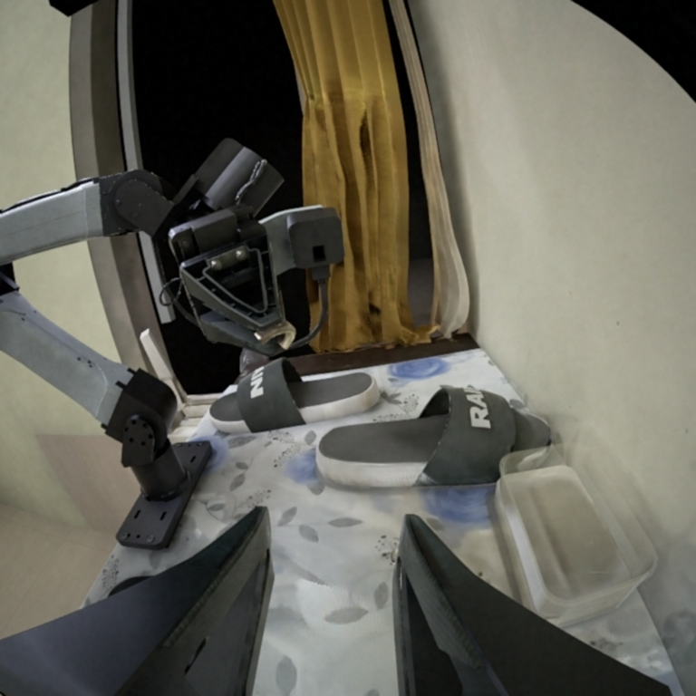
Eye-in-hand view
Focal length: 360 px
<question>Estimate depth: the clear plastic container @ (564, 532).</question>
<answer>The camera is 0.238 m from the clear plastic container @ (564, 532).</answer>
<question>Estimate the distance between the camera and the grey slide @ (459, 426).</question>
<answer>It's 0.345 m away.</answer>
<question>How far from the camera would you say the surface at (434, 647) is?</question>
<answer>The depth is 0.063 m.</answer>
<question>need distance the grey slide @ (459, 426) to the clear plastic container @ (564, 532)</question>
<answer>About 0.151 m, straight-line.</answer>
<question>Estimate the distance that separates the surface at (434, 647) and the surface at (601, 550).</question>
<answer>It comes to 0.255 m.</answer>
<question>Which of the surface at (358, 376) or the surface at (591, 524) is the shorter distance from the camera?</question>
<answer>The surface at (591, 524) is nearer the lens.</answer>
